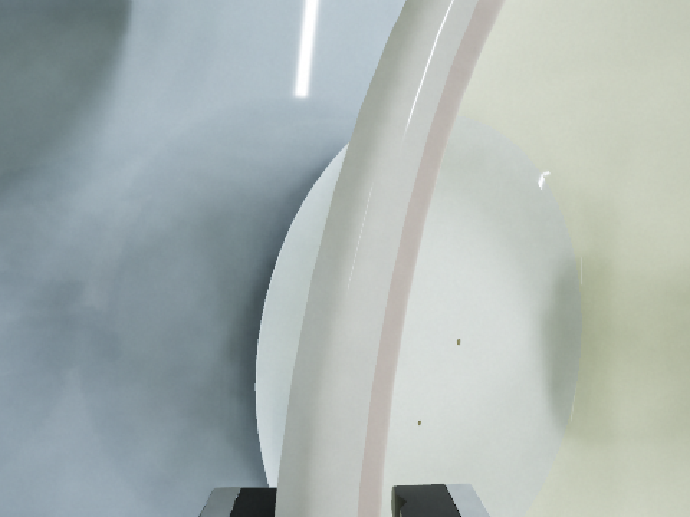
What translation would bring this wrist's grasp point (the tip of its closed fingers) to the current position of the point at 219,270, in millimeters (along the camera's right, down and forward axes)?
(-51, -45, 93)

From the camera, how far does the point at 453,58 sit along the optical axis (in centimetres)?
6.0

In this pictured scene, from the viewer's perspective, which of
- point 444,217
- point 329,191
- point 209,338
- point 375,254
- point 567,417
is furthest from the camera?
point 567,417

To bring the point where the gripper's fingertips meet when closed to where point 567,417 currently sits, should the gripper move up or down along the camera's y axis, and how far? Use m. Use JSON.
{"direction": "down", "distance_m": 0.064}

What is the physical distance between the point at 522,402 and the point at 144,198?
26.3 centimetres

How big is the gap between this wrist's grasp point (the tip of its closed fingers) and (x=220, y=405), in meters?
0.106

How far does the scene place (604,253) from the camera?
309 millimetres

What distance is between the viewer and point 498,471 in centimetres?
27.9

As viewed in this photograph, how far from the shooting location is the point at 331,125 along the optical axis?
21.0 cm

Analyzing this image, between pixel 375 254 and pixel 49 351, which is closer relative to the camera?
pixel 375 254

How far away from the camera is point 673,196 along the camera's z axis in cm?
27.1

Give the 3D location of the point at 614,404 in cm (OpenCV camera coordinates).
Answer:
(18.8, 10.2, 30.6)

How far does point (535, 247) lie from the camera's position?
304 mm

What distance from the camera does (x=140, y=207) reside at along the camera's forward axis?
16.0 cm

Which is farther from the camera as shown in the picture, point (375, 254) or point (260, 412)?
point (260, 412)

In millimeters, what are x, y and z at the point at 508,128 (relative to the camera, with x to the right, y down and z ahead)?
(99, -79, 265)

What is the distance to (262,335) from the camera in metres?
0.159

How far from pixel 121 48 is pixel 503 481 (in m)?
0.313

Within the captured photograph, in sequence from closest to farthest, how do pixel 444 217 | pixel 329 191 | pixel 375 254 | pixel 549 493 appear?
pixel 375 254
pixel 329 191
pixel 444 217
pixel 549 493

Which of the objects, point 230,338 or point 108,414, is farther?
point 230,338

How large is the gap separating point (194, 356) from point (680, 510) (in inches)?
11.62

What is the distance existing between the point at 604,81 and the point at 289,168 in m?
0.171

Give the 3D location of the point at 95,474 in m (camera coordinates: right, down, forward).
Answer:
(-0.087, 0.075, 0.152)

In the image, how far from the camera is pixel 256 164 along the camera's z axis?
187mm

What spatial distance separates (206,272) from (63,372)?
5.8 centimetres

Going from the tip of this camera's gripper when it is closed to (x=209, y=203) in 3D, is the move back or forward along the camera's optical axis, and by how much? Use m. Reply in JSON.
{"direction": "forward", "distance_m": 0.091}

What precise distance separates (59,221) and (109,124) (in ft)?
0.126
